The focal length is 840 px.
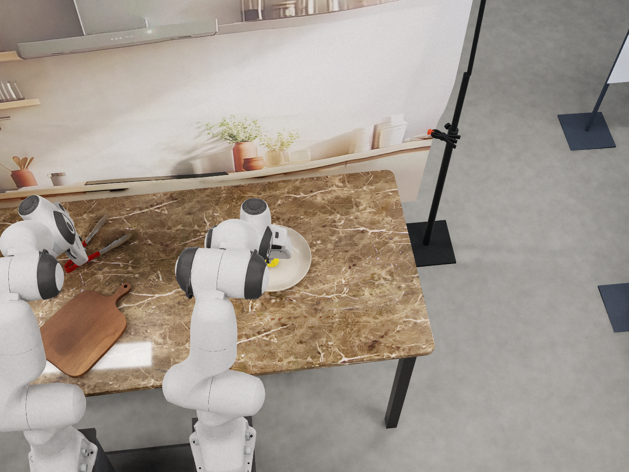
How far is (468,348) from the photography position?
133.17 inches

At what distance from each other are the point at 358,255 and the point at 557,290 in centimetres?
119.8

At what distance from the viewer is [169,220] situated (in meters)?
2.801

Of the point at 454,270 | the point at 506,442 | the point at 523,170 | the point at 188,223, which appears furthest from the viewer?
the point at 523,170

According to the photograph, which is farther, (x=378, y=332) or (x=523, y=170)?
(x=523, y=170)

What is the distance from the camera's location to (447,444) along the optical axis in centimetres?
316.4

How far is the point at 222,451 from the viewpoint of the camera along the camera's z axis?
2.259m

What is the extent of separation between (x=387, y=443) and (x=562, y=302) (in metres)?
0.974

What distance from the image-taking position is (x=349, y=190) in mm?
2885

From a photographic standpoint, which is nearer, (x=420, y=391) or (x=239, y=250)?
(x=239, y=250)

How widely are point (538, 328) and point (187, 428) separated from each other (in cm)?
145.9

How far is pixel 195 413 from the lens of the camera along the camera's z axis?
321.0cm

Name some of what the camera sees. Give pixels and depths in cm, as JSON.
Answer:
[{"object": "brown cutting board", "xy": [77, 329], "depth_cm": 255.6}]

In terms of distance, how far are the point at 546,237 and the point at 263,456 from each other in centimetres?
155.4

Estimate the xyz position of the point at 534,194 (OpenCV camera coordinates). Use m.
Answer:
(0.995, -0.186, 3.809)

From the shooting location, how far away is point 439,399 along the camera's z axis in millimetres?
3262

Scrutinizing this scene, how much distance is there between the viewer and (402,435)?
3179mm

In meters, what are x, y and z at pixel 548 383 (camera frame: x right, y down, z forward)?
(0.918, 0.578, 3.308)
